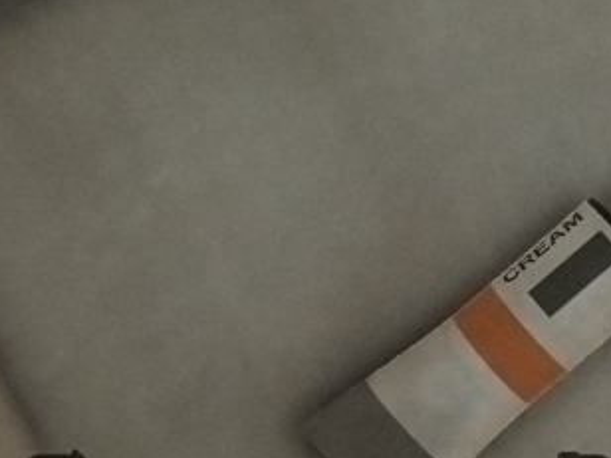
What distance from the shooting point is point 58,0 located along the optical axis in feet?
1.00

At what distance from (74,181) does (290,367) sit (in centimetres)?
7.7

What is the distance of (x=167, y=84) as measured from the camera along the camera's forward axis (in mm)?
308

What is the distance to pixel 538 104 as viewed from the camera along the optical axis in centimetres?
30.6

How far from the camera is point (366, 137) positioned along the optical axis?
0.31m

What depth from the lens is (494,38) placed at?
11.98 inches

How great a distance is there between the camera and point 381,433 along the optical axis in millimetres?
301

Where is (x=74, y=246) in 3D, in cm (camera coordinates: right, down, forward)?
(-6.2, 0.5, 31.5)

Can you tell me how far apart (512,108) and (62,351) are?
0.14 metres

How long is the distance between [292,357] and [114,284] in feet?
0.17

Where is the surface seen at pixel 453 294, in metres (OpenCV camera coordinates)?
(0.040, 0.018, 0.315)

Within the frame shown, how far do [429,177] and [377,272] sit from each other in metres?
0.03

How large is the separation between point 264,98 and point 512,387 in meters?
0.10

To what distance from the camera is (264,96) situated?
1.010 ft

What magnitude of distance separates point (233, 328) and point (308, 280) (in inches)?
0.96

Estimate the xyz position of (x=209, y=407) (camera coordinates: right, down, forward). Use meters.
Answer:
(-0.027, 0.049, 0.321)

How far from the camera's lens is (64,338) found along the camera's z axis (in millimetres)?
319

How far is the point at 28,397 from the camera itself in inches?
12.69
